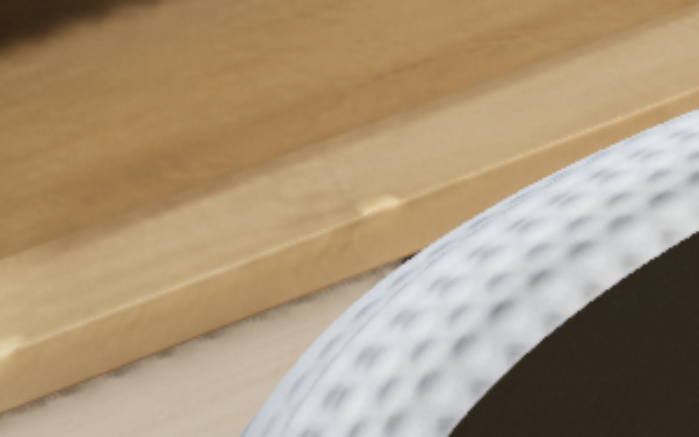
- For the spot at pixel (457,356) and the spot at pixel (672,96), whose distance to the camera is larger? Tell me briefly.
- The spot at pixel (672,96).
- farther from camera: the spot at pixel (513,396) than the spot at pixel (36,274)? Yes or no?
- No.
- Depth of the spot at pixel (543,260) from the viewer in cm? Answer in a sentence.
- It's about 37.5cm away.
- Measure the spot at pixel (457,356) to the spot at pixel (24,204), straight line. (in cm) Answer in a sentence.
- They're about 20.4cm apart.
